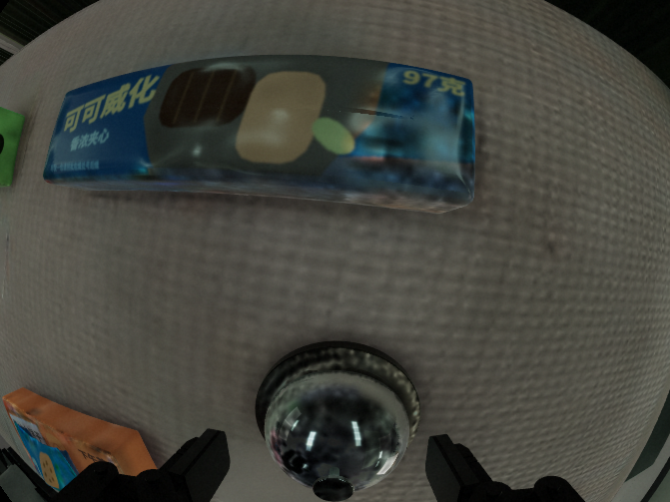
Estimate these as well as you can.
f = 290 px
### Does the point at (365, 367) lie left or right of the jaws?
right

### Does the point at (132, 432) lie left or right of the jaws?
left

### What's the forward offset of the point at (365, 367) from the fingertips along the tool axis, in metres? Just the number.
0.015

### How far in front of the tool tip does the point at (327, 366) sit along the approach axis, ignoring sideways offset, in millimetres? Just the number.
15

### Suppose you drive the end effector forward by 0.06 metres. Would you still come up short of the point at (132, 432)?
No.

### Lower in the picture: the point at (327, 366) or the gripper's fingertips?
The gripper's fingertips.

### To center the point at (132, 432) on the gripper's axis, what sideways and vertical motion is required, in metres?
0.139 to the left / 0.037 down

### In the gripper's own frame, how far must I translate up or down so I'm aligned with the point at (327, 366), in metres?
0.036 up

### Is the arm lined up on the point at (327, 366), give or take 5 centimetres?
Yes.

